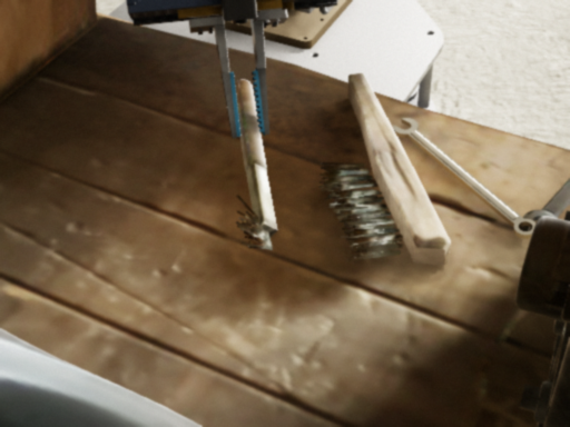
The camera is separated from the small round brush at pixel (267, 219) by 629 mm.
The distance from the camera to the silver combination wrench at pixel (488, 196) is 707 mm.
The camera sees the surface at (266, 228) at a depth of 626 mm.
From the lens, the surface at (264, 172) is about 669 mm away.
